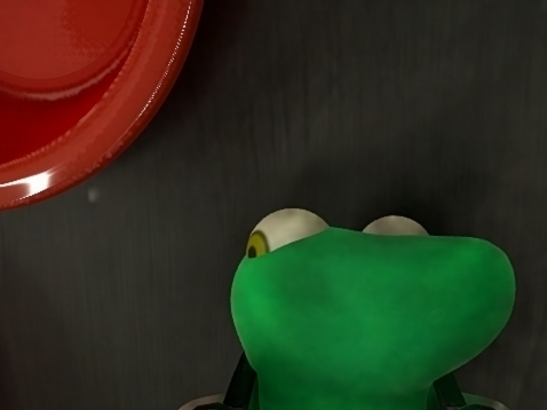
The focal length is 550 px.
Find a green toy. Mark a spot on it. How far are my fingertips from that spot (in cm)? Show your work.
Where the fingertips would meet: at (343, 370), depth ≈ 17.7 cm
Green toy: at (378, 317), depth ≈ 12.0 cm
Forward = object depth - fingertip depth = 12.0 - 17.7 = -5.7 cm
Right of the fingertips ≈ 0.7 cm
Down from the fingertips ≈ -2.6 cm
Total distance = √(forward² + right² + down²) = √((-5.7)² + 0.7² + (-2.6)²) = 6.3 cm
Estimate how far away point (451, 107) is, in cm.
19.4
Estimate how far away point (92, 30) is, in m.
0.206
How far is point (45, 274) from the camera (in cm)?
23.2
